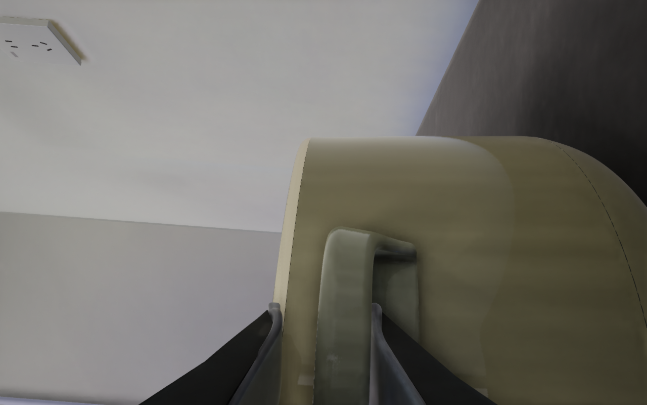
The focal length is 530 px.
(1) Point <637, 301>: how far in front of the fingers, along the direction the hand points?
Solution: 1.0 centimeters
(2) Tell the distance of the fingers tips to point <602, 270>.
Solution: 8.0 centimeters
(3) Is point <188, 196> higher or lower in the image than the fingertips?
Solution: higher
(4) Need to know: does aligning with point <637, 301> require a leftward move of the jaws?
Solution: no
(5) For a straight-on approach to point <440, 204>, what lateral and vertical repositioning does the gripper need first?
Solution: right by 3.7 centimeters, up by 1.9 centimeters
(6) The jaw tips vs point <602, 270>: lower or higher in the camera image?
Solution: lower
